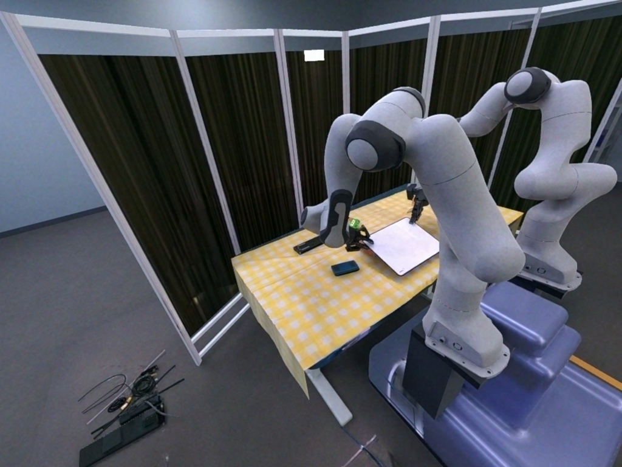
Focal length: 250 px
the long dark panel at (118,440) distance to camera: 1218 mm
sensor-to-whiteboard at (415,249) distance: 1073 mm
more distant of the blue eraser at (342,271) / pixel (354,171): The blue eraser at (342,271)
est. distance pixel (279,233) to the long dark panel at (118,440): 1362 mm
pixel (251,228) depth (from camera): 1672 mm
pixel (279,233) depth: 1803 mm
